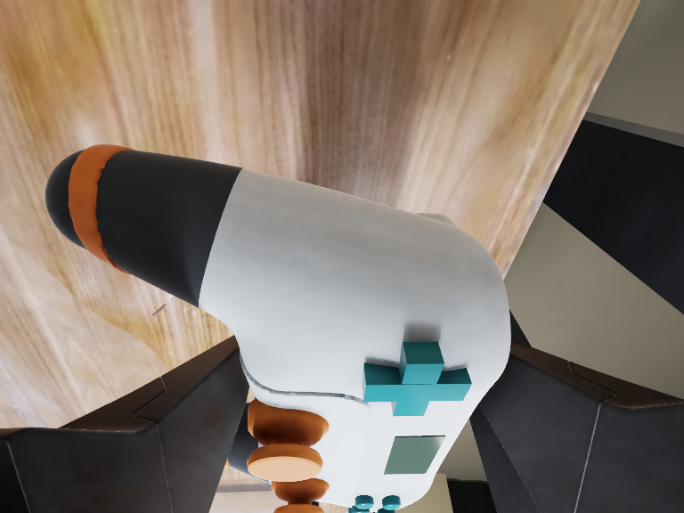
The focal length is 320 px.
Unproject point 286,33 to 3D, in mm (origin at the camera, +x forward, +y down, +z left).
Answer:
(174, -120, 30)

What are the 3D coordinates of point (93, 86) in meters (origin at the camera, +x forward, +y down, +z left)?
(0.193, -0.102, 0.149)

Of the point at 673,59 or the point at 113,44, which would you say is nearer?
the point at 113,44

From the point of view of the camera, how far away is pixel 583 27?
16.6cm

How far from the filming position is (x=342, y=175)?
0.699 feet

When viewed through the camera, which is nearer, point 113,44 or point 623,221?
point 113,44

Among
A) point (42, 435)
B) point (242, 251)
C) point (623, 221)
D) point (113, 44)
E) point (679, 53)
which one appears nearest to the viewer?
point (42, 435)

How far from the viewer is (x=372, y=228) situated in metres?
0.06

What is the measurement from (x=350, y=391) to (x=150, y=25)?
216 millimetres

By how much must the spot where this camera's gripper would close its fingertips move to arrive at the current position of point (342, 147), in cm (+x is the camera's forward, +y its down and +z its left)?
(9.6, -9.8, 0.3)

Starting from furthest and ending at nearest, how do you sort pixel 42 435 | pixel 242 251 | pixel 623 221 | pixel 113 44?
pixel 623 221 > pixel 113 44 > pixel 242 251 > pixel 42 435

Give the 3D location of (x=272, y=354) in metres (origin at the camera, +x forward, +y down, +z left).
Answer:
(0.066, 0.020, 0.014)

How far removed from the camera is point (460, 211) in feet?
0.73

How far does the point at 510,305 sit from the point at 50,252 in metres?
1.46

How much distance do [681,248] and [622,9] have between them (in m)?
0.30

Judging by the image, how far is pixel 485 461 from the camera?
25.90 inches

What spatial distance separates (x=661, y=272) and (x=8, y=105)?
1.932 feet

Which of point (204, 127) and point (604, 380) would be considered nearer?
point (604, 380)

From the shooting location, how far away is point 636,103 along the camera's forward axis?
37.06 inches

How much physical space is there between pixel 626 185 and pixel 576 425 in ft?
1.60

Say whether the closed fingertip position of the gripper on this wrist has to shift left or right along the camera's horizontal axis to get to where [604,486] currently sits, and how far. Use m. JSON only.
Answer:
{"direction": "right", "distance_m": 0.044}

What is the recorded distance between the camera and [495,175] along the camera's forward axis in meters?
0.21

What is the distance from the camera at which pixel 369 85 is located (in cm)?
18.5

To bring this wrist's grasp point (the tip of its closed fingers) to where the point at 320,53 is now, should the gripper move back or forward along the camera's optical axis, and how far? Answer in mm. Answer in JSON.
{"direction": "forward", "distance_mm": 70}

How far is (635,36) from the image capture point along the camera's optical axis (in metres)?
0.86

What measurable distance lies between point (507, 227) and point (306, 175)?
144 millimetres

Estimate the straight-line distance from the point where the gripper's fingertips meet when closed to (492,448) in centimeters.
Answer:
70.1
